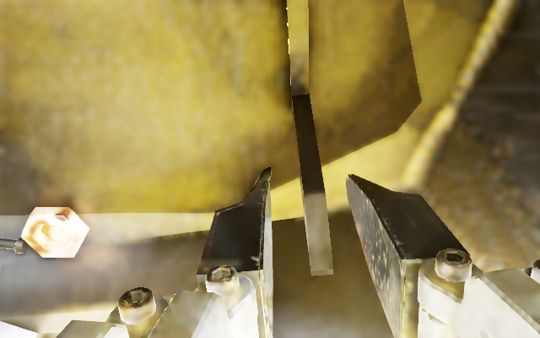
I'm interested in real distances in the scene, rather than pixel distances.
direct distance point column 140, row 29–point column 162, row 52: 1 centimetre
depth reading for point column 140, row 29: 13 centimetres
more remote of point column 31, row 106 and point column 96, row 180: Point column 96, row 180
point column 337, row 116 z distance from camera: 16 centimetres
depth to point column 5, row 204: 17 centimetres
